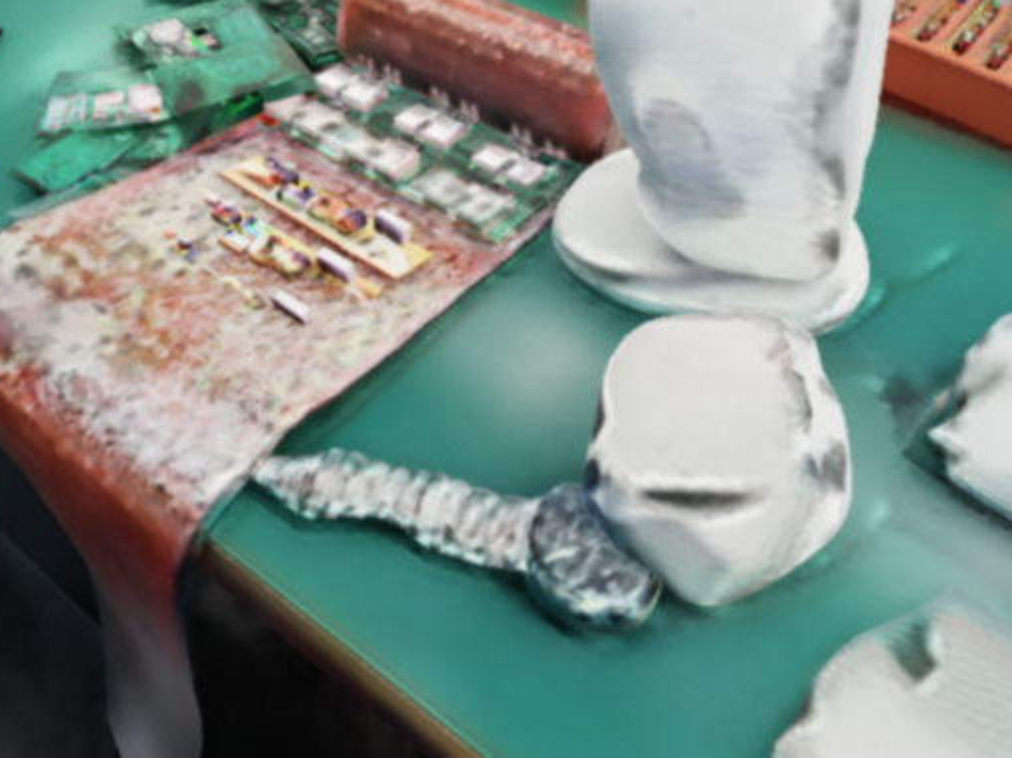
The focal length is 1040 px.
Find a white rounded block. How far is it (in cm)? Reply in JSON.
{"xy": [704, 454], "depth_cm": 28.9}
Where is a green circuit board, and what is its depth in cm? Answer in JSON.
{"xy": [218, 74], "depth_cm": 47.0}
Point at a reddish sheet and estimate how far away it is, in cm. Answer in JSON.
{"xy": [30, 351], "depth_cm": 37.3}
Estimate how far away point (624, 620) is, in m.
0.298
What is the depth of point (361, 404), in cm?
37.2
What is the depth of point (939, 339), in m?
0.405
